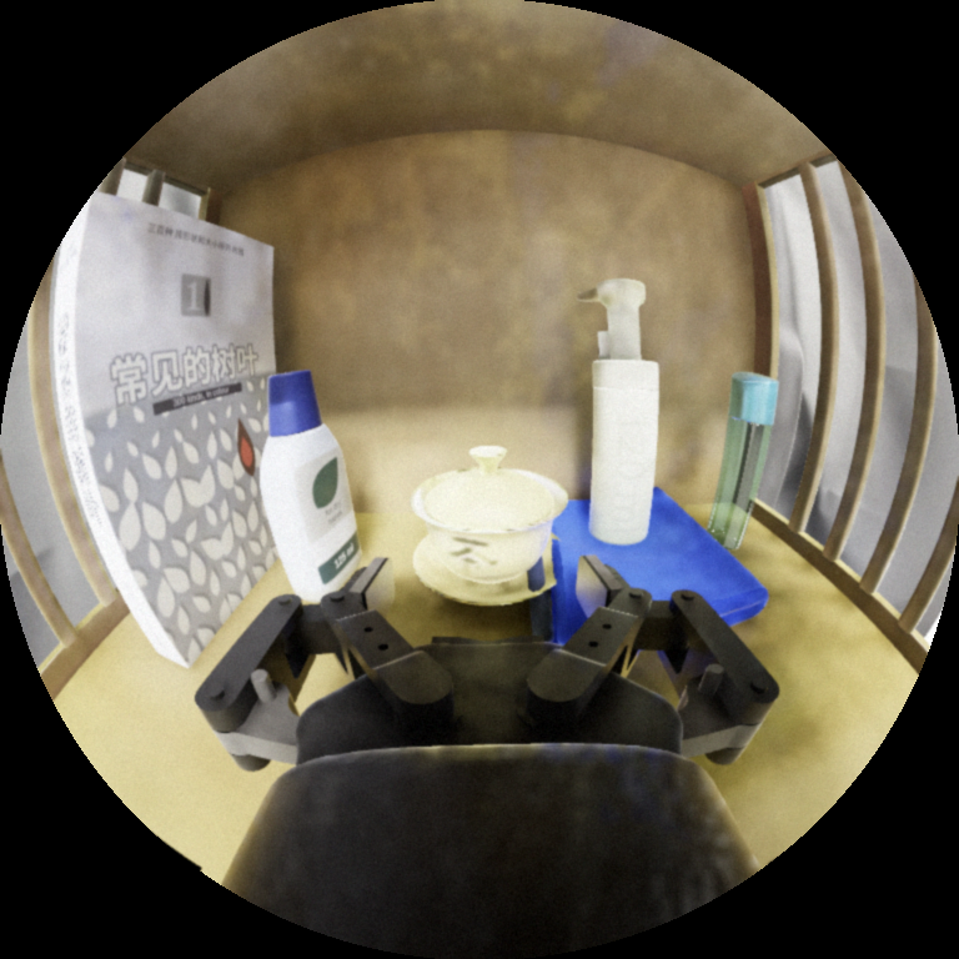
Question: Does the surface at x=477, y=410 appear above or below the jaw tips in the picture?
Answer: Above

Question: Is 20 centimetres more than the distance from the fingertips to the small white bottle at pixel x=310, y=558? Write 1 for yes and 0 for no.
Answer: 1

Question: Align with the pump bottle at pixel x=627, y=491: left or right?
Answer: Right

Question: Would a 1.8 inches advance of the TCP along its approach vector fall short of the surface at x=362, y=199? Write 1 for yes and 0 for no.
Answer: 1

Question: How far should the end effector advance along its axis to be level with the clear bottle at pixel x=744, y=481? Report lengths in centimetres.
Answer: 5 centimetres

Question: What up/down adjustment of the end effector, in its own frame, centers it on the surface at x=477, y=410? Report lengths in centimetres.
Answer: Up by 8 centimetres

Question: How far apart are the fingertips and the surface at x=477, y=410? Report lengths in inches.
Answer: 6 inches

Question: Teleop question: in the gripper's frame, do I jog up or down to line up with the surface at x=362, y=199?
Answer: Up

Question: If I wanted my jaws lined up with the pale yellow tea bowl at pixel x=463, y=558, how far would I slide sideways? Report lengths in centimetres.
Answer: 1 centimetre to the left

